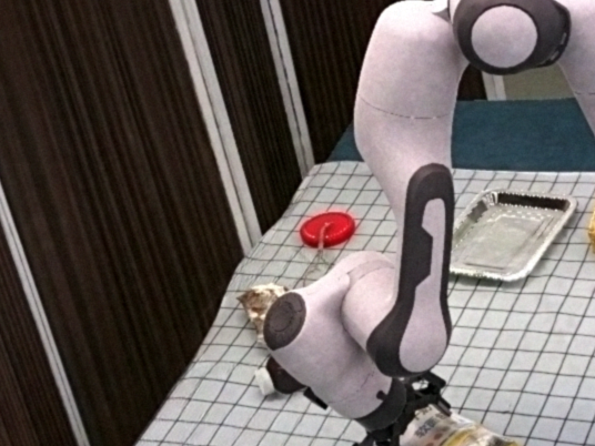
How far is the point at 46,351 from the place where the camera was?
224.9cm

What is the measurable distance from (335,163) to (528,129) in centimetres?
34.8

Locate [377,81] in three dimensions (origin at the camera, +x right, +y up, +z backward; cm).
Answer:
(8.7, 15.4, -169.1)

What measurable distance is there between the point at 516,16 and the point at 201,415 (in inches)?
34.83

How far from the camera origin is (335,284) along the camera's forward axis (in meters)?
1.82

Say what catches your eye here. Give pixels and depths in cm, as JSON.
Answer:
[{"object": "tray", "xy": [506, 216], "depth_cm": 250.8}, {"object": "red disc", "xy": [341, 230], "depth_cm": 255.7}]

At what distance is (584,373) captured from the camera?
83.43 inches

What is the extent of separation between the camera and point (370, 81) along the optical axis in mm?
1701

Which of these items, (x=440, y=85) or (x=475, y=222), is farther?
(x=475, y=222)

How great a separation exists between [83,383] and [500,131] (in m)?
0.89

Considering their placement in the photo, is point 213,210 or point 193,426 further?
point 213,210

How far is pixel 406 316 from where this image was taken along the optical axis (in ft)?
5.72

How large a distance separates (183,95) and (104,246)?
0.939 ft

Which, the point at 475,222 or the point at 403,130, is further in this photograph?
the point at 475,222

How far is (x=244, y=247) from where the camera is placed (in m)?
2.63

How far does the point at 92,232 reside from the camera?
2.32 metres

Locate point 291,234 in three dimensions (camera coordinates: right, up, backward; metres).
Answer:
(-0.010, -0.019, -2.607)

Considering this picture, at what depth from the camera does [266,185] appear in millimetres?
2764
